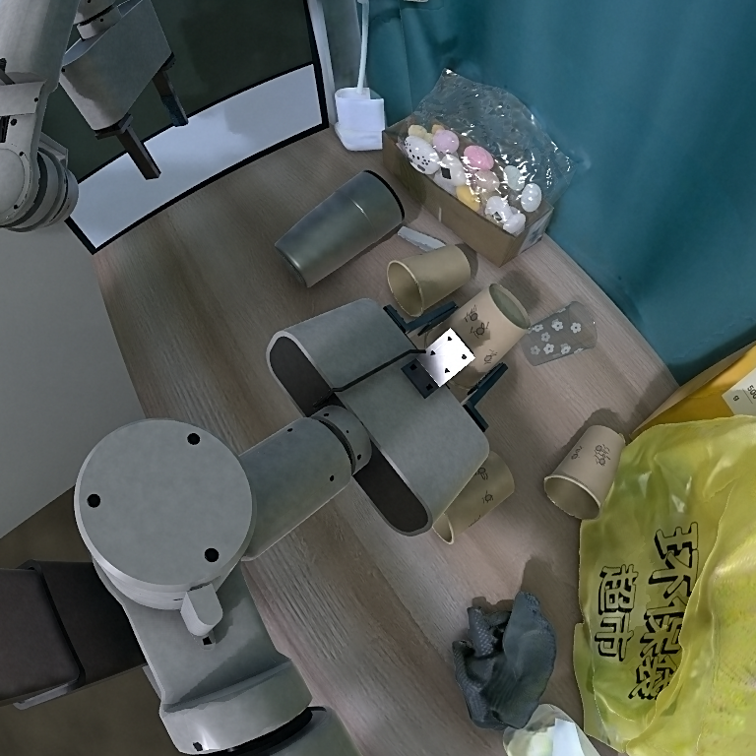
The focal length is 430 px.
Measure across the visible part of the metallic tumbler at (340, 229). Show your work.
Physical span ≈ 7.9 cm
Endpoints: (321, 203), (358, 253)
Span in pixels = √((358 − 321)² + (253 − 203)²) = 62 px
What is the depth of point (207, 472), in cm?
13.3
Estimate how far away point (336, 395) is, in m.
0.267
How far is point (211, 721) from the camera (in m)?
0.108
